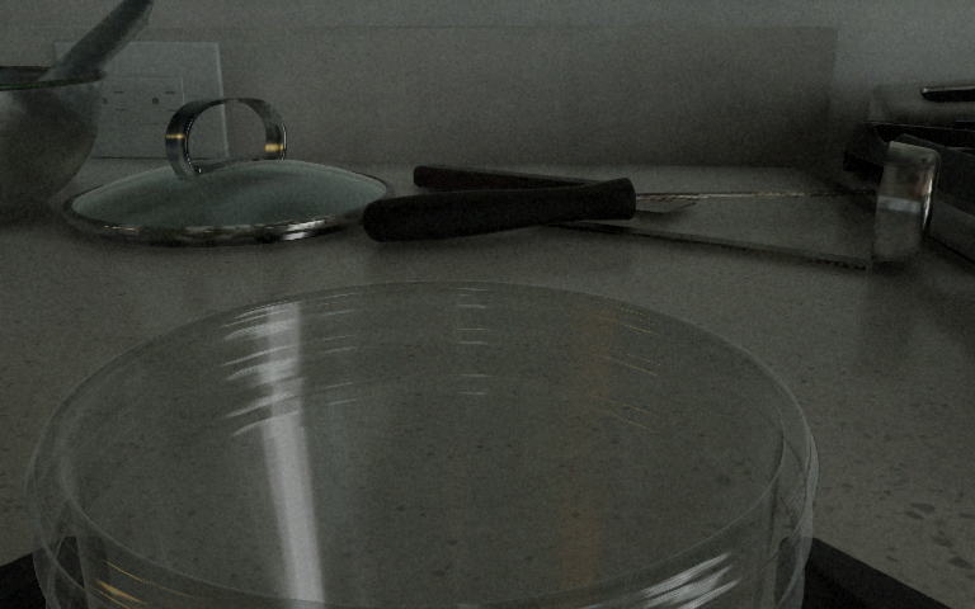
Before approaching the small steel ladle, the arm must first move 6.8 inches right and 0.3 inches up.
Relative to the jaws, the side-to-side position of the black handled utensil near x=516, y=212 is 0.8 inches right.
To face the glass pot lid near x=281, y=204 head-on, the hand should translate 3.8 inches left and 0.0 inches up.
